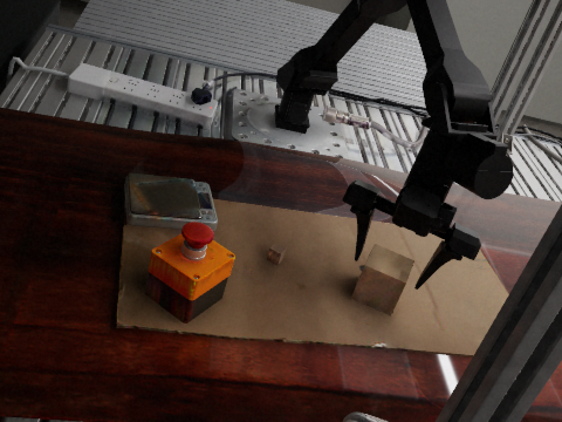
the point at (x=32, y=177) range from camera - 38.4 in
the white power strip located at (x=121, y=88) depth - 47.9 in
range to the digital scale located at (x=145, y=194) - 38.1 in
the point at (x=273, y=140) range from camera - 48.6 in
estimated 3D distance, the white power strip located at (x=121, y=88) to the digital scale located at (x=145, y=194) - 12.9 in
